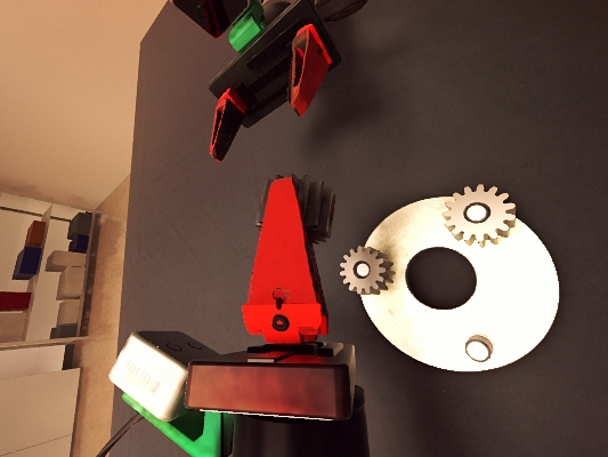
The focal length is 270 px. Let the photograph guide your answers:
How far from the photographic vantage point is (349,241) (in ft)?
0.94

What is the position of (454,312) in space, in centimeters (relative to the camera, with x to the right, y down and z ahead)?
(11.4, 6.5, 21.7)

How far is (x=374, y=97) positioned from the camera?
30.9 centimetres

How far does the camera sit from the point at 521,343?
19.3 cm

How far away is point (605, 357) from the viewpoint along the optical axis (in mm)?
179

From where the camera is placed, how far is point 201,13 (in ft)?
0.60

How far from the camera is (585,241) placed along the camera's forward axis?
0.19 m

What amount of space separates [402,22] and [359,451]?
387 millimetres

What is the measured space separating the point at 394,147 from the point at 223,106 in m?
0.17

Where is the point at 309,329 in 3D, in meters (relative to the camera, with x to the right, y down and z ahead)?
(0.001, 0.037, 0.099)

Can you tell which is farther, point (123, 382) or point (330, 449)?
point (123, 382)

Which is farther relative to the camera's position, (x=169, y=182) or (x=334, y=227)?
(x=169, y=182)

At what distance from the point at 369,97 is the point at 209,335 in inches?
14.97

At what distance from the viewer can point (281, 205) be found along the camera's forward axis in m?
0.12

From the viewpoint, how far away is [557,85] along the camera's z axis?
221mm

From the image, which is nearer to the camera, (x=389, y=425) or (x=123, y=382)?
(x=123, y=382)

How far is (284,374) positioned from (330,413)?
0.048ft
